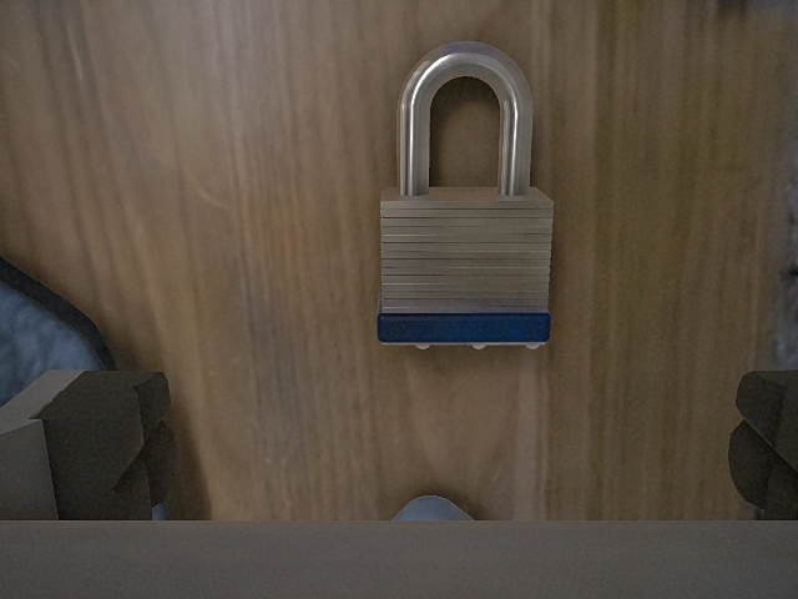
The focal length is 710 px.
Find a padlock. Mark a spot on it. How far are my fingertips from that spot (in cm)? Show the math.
Where the fingertips would meet: at (452, 415), depth ≈ 9.9 cm
Padlock: at (473, 267), depth ≈ 17.3 cm
Forward = object depth - fingertip depth = 17.3 - 9.9 = 7.4 cm
Right of the fingertips ≈ 1.1 cm
Down from the fingertips ≈ -2.4 cm
Total distance = √(forward² + right² + down²) = √(7.4² + 1.1² + (-2.4)²) = 7.9 cm
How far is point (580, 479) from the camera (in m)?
0.22
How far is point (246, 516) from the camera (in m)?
0.22
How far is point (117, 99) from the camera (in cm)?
18.5
